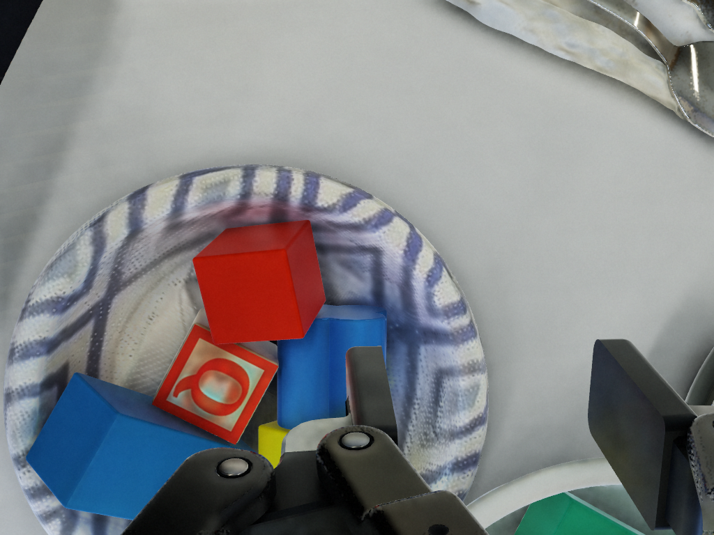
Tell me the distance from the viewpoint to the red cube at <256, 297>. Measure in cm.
24.0 centimeters
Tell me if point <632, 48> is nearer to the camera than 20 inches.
yes
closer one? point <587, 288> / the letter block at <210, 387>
the letter block at <210, 387>
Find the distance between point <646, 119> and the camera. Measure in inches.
11.4 inches
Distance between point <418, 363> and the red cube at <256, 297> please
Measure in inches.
2.7 inches
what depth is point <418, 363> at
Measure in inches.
10.9 inches
